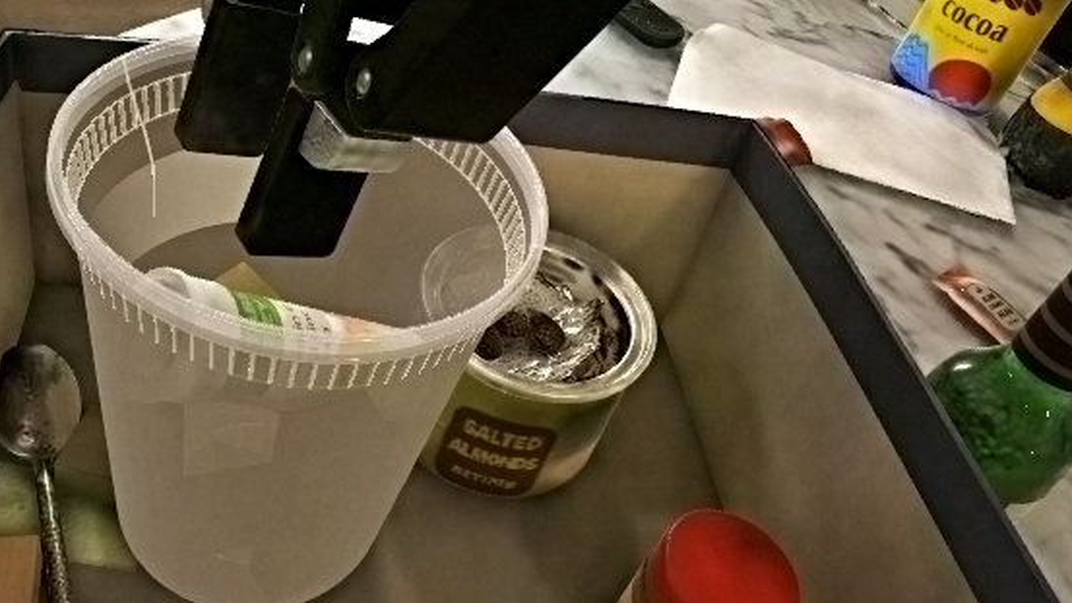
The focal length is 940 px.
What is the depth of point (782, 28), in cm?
74.1
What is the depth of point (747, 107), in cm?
61.6
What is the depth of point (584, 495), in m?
0.35
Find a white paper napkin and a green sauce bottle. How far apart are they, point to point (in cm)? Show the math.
White paper napkin: at (910, 156), depth ≈ 61.7 cm
Green sauce bottle: at (1038, 404), depth ≈ 28.2 cm
Difference across the image ≈ 16.7 cm
Depth difference = 61.7 - 28.2 = 33.5 cm
Total distance = √(difference across the image² + depth difference²) = √(16.7² + 33.5²) = 37.4 cm
